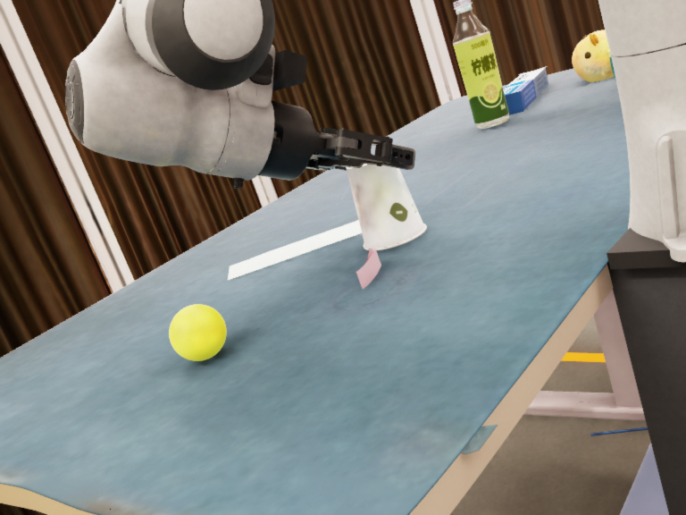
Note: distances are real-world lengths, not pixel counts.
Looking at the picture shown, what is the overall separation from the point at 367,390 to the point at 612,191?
36.7 centimetres

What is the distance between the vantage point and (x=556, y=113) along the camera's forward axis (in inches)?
46.83

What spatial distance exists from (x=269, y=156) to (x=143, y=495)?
0.349m

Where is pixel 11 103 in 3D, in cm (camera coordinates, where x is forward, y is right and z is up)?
(141.3, -62.8, 29.1)

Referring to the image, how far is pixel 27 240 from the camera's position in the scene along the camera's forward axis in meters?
1.429

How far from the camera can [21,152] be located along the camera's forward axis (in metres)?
1.425

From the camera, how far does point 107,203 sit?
5.103 feet

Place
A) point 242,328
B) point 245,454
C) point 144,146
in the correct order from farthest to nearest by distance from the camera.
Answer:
1. point 242,328
2. point 144,146
3. point 245,454

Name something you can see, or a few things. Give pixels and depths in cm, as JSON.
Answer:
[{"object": "white bookmark", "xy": [349, 229], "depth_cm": 93.2}, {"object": "bottle", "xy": [470, 46], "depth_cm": 120.9}, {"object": "pink strip", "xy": [373, 266], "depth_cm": 73.0}, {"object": "yellow ball", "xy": [193, 340], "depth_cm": 64.1}]

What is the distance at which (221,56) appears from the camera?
57.0 cm

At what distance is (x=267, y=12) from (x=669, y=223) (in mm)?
342

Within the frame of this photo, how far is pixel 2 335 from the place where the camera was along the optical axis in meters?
1.397

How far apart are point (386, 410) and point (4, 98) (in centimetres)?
121.1

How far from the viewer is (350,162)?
29.75 inches

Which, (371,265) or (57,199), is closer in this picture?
(371,265)

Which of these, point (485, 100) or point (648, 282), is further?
point (485, 100)

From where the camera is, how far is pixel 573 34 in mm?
2034

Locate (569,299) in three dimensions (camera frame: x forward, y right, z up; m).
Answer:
(0.536, 0.162, -0.030)
